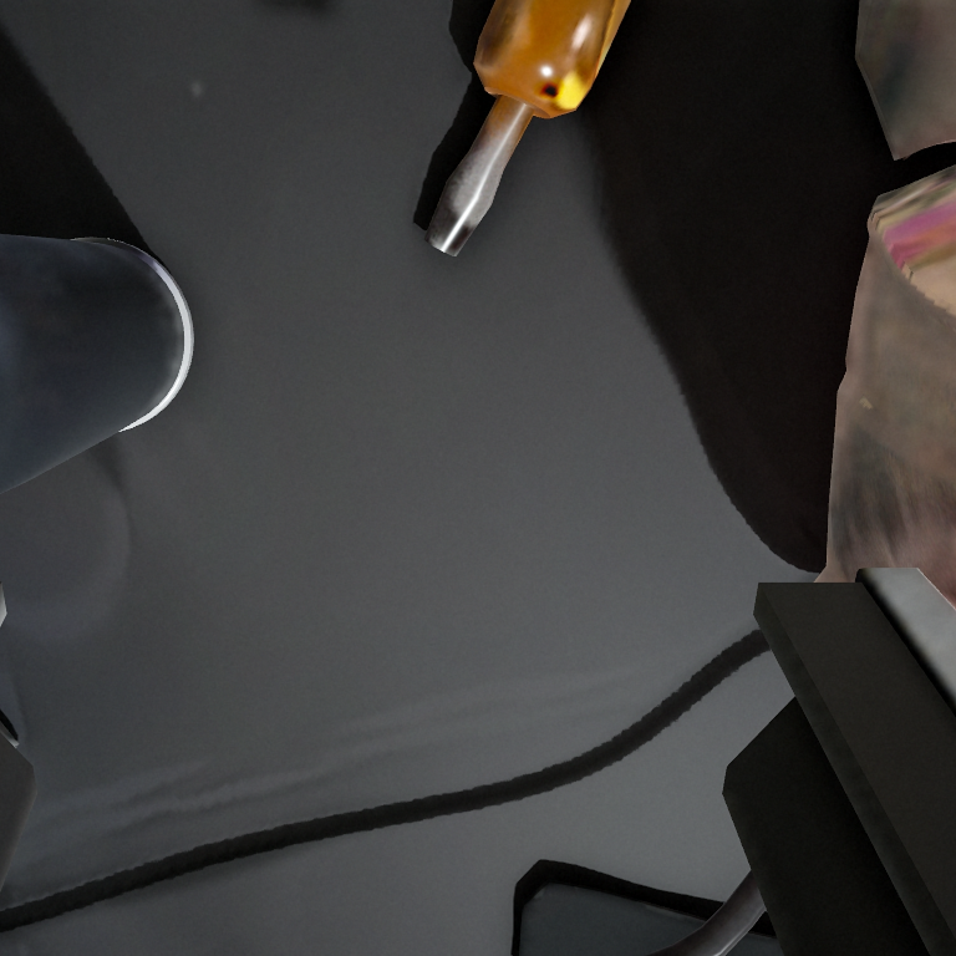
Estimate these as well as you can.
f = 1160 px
Follow the gripper's pointing line: does it get within 2 cm of the orange stubby screwdriver?
Options: No | Yes
-> No
What's the horizontal offset of the point at <748, 138> from the tool tip in this view?
Options: 7.1 cm to the left | 7.1 cm to the right
-> 7.1 cm to the right
What is the point at <513, 61>'s position relative to the fingertips, in the tool frame?
Options: 2.4 cm to the left, 2.8 cm down, 13.9 cm forward | 2.4 cm to the right, 2.8 cm down, 13.9 cm forward | 2.4 cm to the left, 2.8 cm up, 13.9 cm forward | 2.4 cm to the right, 2.8 cm up, 13.9 cm forward
-> 2.4 cm to the right, 2.8 cm up, 13.9 cm forward
how far is the hand from the point at <632, 244> at the finger tips
Options: 15.6 cm | 31.6 cm
-> 15.6 cm
How far in front of the end effector tip, along its axis, is the orange stubby screwdriver?
Options: 56.2 cm | 35.3 cm | 13.9 cm | 22.1 cm
-> 13.9 cm
How far forward along the gripper's axis does the point at <748, 138> sit relative to the gripper's fingertips?
Options: 9.4 cm | 39.9 cm | 24.7 cm | 15.3 cm
-> 15.3 cm
How far above or below the gripper's pointing line is the point at <748, 138> in the wrist camera image?
-> 1.2 cm up.
